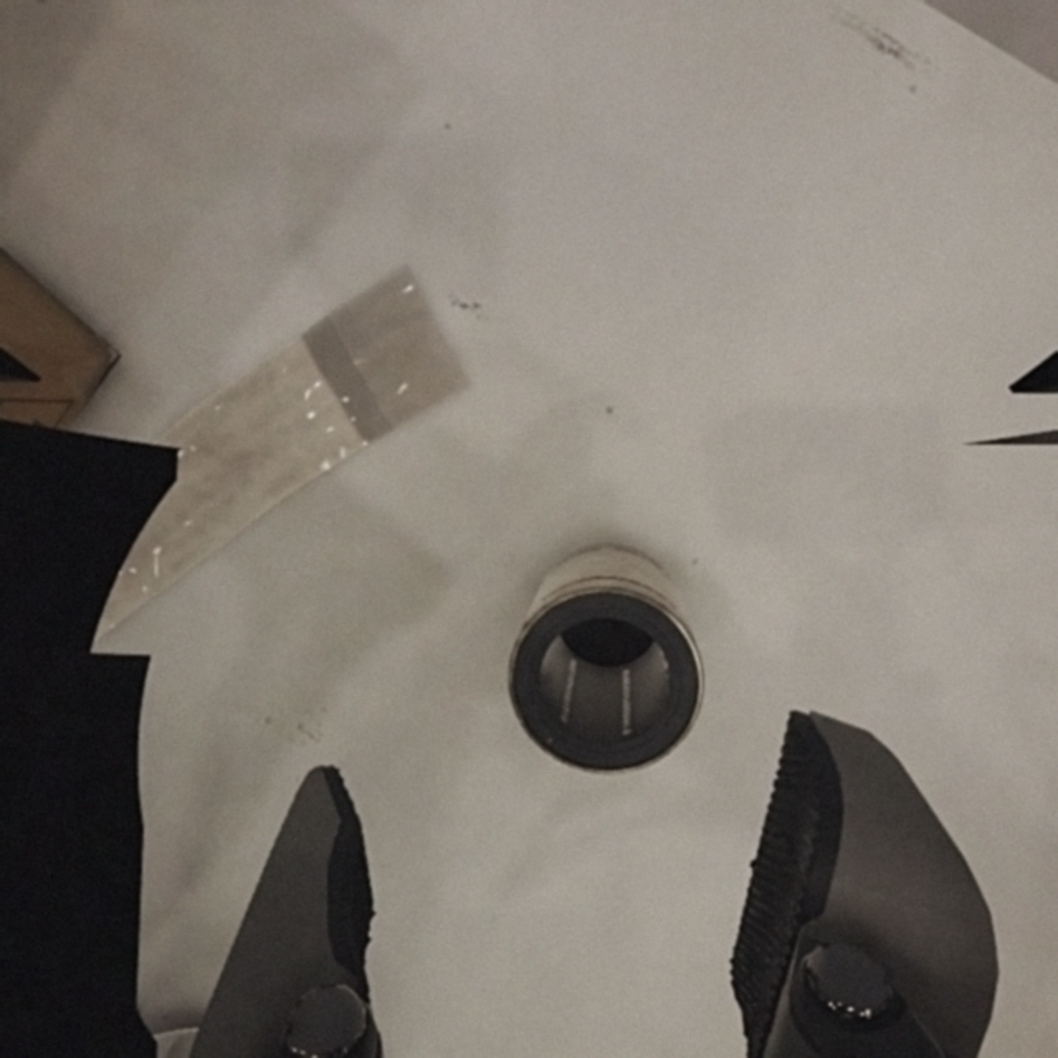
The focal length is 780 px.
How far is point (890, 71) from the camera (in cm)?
24.0
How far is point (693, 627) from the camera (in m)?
0.27
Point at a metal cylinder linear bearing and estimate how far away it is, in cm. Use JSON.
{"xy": [607, 579], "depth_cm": 21.1}
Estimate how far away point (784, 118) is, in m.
0.25
